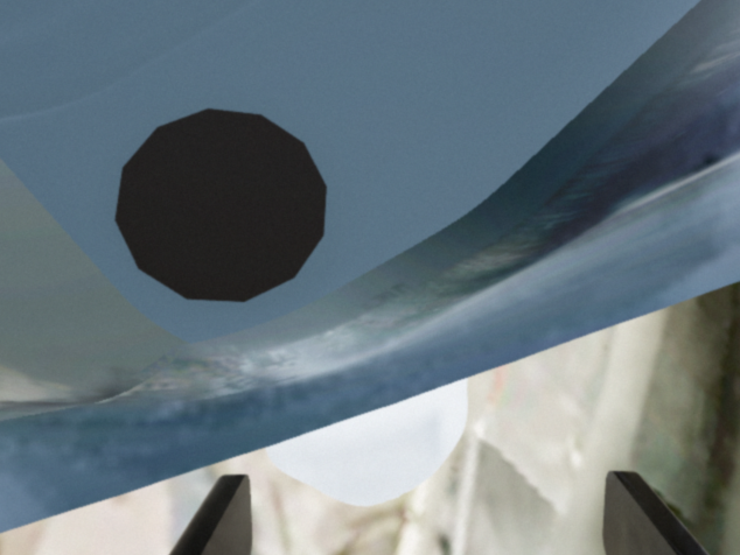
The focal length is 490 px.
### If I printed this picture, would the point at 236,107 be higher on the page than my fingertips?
Yes

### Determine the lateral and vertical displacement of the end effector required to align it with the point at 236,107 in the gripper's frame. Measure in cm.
6.1 centimetres to the left / 10.3 centimetres up

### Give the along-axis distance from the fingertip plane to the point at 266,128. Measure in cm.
Approx. 3.5 centimetres

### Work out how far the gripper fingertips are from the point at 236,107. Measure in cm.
Approx. 12.9 centimetres

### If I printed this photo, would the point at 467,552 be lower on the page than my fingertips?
Yes

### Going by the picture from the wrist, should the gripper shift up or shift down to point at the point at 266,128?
Up

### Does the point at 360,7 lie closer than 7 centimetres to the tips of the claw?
No

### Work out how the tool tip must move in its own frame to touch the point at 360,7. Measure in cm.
2.1 centimetres to the left / 14.2 centimetres up / 7.0 centimetres forward

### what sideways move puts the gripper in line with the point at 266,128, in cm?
4.7 centimetres to the left

